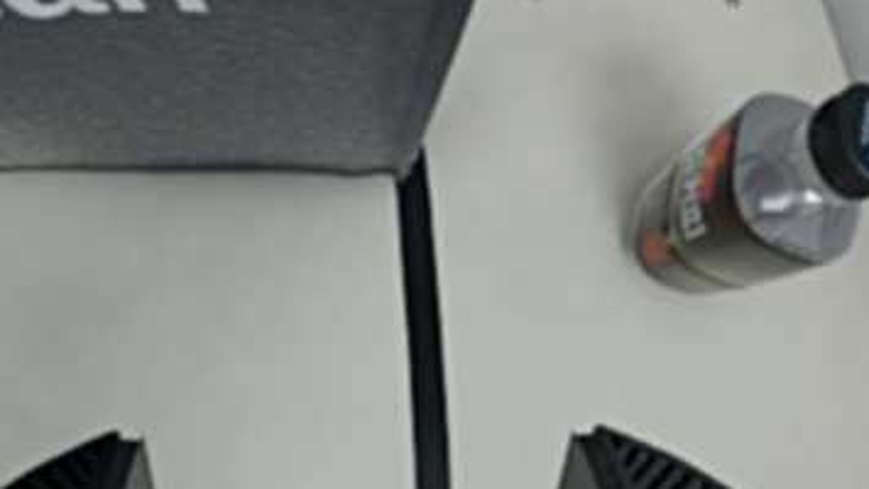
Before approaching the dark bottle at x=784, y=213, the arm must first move 161 millimetres right and 12 millimetres up.
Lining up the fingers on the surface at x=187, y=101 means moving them 61 millimetres left and 36 millimetres up.
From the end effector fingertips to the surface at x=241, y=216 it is 227 millimetres.
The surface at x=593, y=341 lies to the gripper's right.
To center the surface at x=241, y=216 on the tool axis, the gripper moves 51 millimetres left and 40 millimetres down.
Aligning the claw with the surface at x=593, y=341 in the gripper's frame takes 127 millimetres right and 92 millimetres down.
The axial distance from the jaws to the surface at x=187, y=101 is 156 millimetres.
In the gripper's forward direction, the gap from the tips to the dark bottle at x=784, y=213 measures 100 millimetres.
